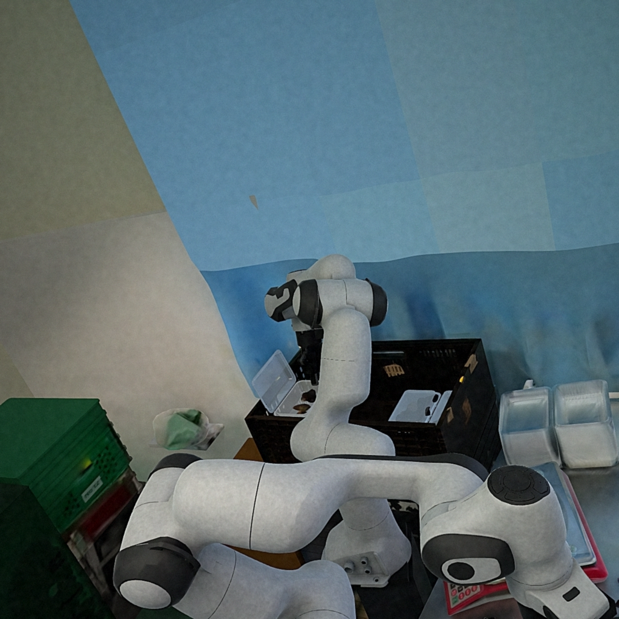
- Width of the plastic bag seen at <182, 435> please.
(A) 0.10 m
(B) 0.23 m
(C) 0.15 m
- (B)
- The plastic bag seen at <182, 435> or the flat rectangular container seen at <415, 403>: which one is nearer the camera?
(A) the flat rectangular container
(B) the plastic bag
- (A)
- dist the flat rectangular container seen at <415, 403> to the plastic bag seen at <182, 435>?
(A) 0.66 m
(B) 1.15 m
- (B)
